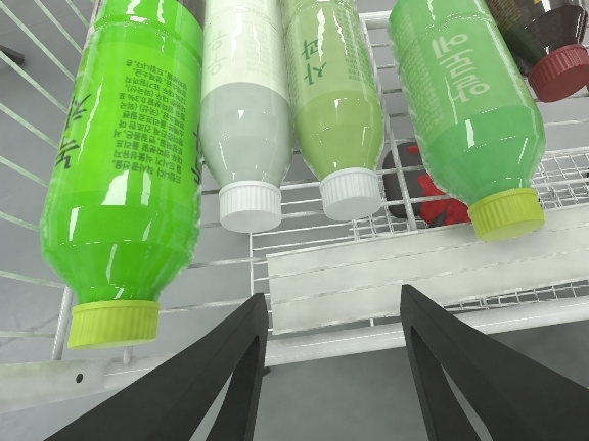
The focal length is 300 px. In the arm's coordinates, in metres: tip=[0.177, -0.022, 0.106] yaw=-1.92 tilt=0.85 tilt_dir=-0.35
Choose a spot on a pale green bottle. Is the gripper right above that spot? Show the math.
Pale green bottle: at (318, 92)
Where the gripper would land: (334, 312)
Offset right in the image: about -0.003 m
Offset up in the image: about 0.107 m
Image right, in the arm's axes = (cos(yaw), sin(yaw)) = (cos(-1.92), sin(-1.92)) = (-0.342, -0.940)
Image up, in the arm's axes = (-sin(yaw), cos(yaw)) = (0.940, -0.342)
Move = offset right * image right + offset up * image up = -0.003 * (-0.342, -0.940) + 0.107 * (0.940, -0.342) = (0.102, -0.034) m
Goal = tip + move = (0.177, -0.022) + (0.102, -0.034) = (0.279, -0.056) m
Distance to move = sqrt(0.102^2 + (-0.034)^2) = 0.108 m
Lined up (within 0.02 m)? 0.108 >= 0.02, so no
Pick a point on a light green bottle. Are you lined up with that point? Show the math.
Light green bottle: at (477, 141)
Where the gripper would land: (334, 312)
Offset right in the image: about 0.071 m
Offset up in the image: about 0.069 m
Image right, in the arm's axes = (cos(yaw), sin(yaw)) = (cos(-1.92), sin(-1.92)) = (-0.342, -0.940)
Image up, in the arm's axes = (-sin(yaw), cos(yaw)) = (0.940, -0.342)
Move = offset right * image right + offset up * image up = 0.071 * (-0.342, -0.940) + 0.069 * (0.940, -0.342) = (0.041, -0.090) m
Goal = tip + move = (0.177, -0.022) + (0.041, -0.090) = (0.218, -0.112) m
Distance to move = sqrt(0.041^2 + (-0.090)^2) = 0.099 m
Lined up (within 0.02 m)? 0.099 >= 0.02, so no
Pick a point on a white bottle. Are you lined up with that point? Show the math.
White bottle: at (235, 60)
Where the gripper would land: (334, 312)
Offset right in the image: about -0.047 m
Offset up in the image: about 0.130 m
Image right, in the arm's axes = (cos(yaw), sin(yaw)) = (cos(-1.92), sin(-1.92)) = (-0.342, -0.940)
Image up, in the arm's axes = (-sin(yaw), cos(yaw)) = (0.940, -0.342)
Move = offset right * image right + offset up * image up = -0.047 * (-0.342, -0.940) + 0.130 * (0.940, -0.342) = (0.138, 0.000) m
Goal = tip + move = (0.177, -0.022) + (0.138, 0.000) = (0.315, -0.022) m
Distance to move = sqrt(0.138^2 + 0.000^2) = 0.138 m
Lined up (within 0.02 m)? 0.138 >= 0.02, so no
